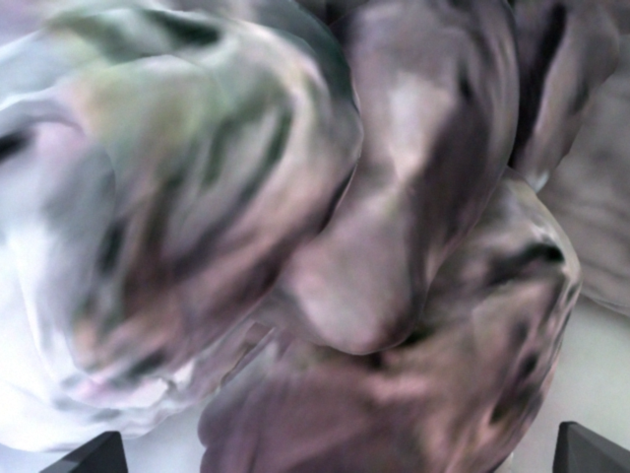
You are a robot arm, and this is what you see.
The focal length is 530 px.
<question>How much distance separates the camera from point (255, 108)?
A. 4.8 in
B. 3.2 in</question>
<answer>B. 3.2 in</answer>
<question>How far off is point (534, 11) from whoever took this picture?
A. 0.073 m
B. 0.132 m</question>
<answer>B. 0.132 m</answer>
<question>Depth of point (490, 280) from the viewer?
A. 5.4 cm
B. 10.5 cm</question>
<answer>B. 10.5 cm</answer>
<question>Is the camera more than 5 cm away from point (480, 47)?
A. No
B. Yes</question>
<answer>B. Yes</answer>
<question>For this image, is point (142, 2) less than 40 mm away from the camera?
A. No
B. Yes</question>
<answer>A. No</answer>
